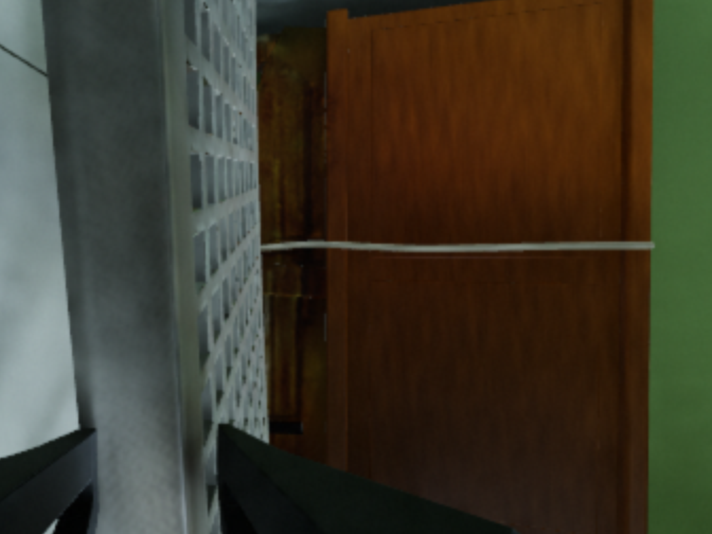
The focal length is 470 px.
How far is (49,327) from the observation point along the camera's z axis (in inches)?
14.54

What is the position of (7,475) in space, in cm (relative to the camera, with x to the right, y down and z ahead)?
(-4.6, 2.8, 5.0)

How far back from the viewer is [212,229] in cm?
13.6

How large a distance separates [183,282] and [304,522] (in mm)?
59

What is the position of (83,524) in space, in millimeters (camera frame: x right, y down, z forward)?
(-55, 53, 82)

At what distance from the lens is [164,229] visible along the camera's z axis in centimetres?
8.5

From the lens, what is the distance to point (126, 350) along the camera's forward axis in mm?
88

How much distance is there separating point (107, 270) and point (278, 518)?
0.185ft

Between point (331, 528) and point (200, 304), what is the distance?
76 mm

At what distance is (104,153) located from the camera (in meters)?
0.080

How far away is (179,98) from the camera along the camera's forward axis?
9.1cm

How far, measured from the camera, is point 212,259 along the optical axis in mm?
138

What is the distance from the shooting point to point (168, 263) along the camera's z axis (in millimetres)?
86

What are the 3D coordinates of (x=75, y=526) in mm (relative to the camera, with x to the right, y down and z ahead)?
(-57, 53, 81)

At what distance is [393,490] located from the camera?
63 millimetres
